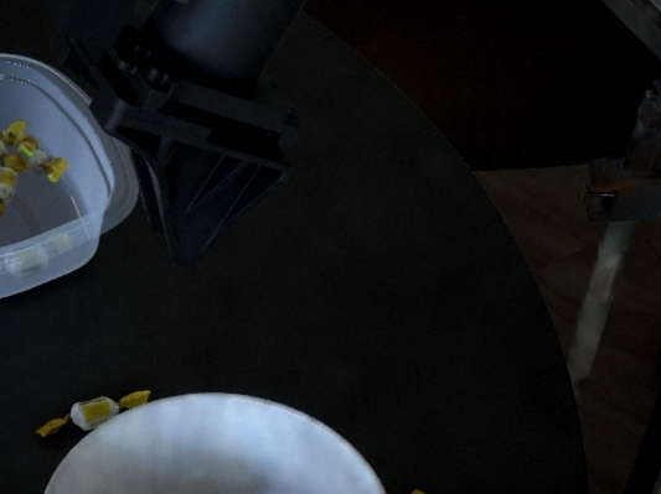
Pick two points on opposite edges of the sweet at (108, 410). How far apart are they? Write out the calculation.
Real span ~ 5.7 cm
Edge pixels: (42, 426), (147, 401)
Apparent span = sqrt((147 - 42)**2 + (426 - 401)**2) = 108 px
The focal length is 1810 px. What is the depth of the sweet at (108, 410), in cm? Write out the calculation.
Depth = focal length * real span / apparent span = 1810 * 5.7 / 108 = 95.5 cm
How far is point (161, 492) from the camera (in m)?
0.88
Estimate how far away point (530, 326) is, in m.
1.03
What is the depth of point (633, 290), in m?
2.12
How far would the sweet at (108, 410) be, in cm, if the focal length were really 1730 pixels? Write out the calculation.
Depth = focal length * real span / apparent span = 1730 * 5.7 / 108 = 91.3 cm
